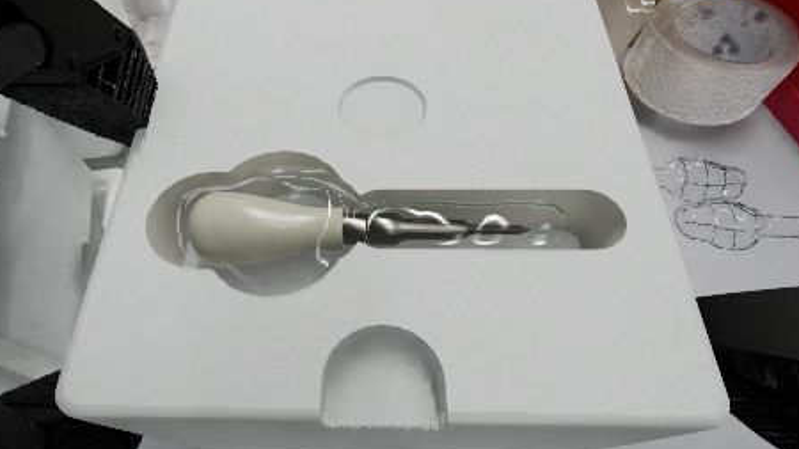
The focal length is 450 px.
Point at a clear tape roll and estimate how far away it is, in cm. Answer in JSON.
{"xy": [734, 32], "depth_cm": 36.1}
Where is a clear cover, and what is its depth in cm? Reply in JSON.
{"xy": [737, 224], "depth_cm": 31.3}
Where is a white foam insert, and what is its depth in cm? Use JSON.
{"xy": [435, 288], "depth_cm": 12.2}
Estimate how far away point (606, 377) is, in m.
0.11
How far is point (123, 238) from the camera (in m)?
0.13
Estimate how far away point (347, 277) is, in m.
0.12
